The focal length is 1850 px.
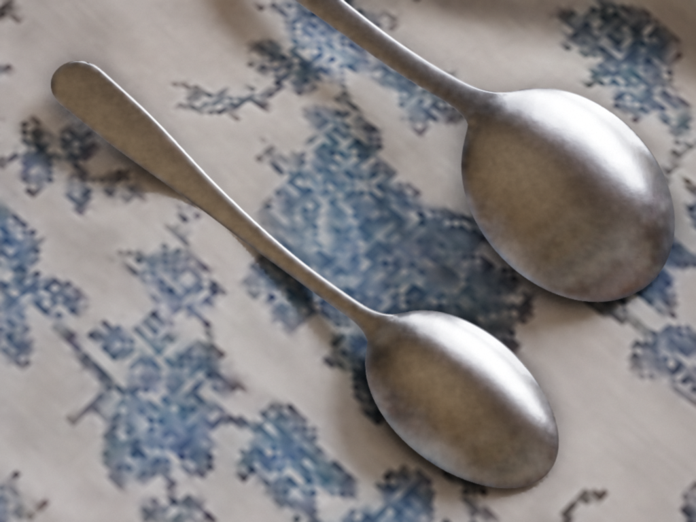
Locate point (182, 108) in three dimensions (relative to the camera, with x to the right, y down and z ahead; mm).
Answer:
(-37, -34, 417)

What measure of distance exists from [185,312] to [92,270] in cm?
2.2

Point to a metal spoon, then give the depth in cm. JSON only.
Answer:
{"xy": [590, 213], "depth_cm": 39.6}

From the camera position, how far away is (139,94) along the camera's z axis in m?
0.42

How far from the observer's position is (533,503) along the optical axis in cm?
37.7

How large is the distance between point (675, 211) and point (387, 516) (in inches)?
3.88

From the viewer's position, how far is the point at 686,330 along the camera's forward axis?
1.310 ft

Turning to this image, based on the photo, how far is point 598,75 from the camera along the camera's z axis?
430 millimetres

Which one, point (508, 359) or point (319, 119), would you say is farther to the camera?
point (319, 119)

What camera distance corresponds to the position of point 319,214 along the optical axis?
0.41 metres

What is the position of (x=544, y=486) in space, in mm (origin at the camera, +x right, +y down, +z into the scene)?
(40, 46, 379)

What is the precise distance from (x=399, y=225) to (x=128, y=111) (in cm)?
6.5

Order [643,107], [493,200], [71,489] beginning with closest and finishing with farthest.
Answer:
[71,489] < [493,200] < [643,107]

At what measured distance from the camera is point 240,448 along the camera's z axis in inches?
14.88

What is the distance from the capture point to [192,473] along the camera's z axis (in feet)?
1.23

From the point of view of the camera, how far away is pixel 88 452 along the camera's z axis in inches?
14.77

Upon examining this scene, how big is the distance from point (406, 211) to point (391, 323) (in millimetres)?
32

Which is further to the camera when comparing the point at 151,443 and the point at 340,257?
the point at 340,257
